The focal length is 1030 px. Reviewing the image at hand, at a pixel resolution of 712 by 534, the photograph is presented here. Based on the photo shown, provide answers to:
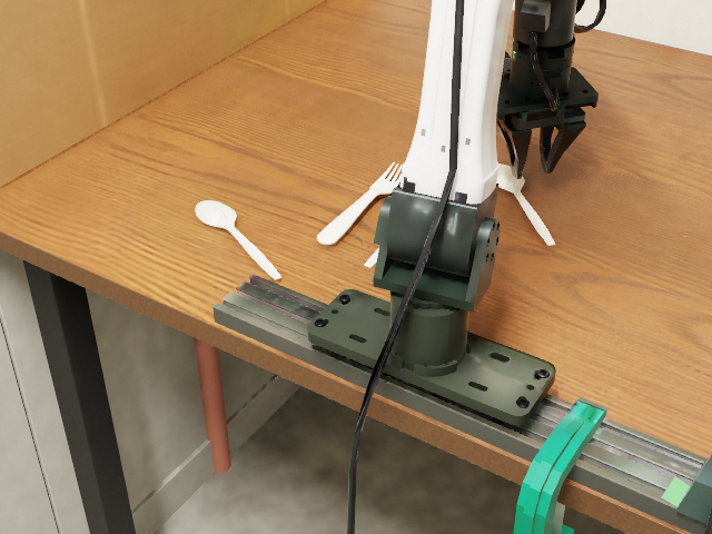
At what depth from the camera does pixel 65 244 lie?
3.409 ft

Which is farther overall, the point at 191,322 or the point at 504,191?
the point at 504,191

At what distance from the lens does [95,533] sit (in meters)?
1.405

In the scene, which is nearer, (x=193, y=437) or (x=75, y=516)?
(x=75, y=516)

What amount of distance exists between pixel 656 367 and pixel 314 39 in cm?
75.7

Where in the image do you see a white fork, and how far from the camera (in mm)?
(365, 200), 1079 mm

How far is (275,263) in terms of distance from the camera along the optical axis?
1.010 m

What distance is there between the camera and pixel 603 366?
884mm

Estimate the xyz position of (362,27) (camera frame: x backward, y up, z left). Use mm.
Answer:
(-1471, 343, -9)

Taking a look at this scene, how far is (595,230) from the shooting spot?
105.1 cm

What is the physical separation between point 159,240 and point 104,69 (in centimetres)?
27.6

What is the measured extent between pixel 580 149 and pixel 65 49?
1.945 feet

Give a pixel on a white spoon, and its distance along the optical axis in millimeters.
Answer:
(506, 172), 1115 millimeters

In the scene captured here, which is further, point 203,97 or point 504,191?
point 203,97

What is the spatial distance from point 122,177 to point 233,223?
16.8 cm

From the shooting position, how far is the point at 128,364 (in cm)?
147.5

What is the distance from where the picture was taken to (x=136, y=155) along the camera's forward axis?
1.182 metres

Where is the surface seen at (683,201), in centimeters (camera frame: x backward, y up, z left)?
(-109.4, 6.9, -34.9)

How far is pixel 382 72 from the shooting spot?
53.18 inches
